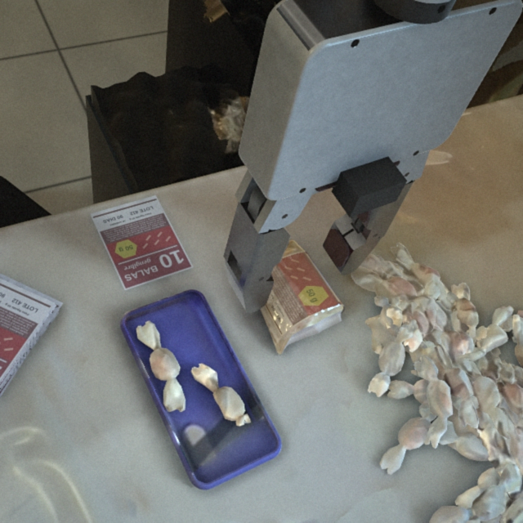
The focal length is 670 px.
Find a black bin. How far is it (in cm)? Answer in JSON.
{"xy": [111, 172], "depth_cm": 128.9}
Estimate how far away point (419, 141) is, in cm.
46.5
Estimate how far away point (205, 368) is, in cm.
56.0
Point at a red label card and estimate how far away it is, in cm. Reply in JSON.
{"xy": [131, 230], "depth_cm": 63.8}
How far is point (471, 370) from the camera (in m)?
0.589
